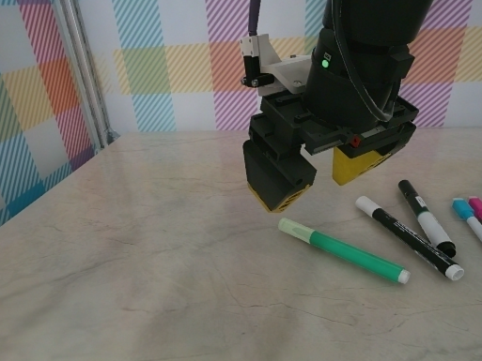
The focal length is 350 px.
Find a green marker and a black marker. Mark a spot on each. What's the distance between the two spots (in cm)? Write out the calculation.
Green marker: pixel (378, 265), depth ≈ 31.7 cm
Black marker: pixel (416, 241), depth ≈ 34.1 cm
Offset in the image plane ≈ 5.2 cm
Depth offset = 34.1 - 31.7 = 2.4 cm
Straight-line distance = sqrt(offset in the image plane^2 + depth offset^2) = sqrt(5.2^2 + 2.4^2) = 5.7 cm
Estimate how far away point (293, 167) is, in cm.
24.7
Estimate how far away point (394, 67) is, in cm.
20.2
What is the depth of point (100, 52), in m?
0.693
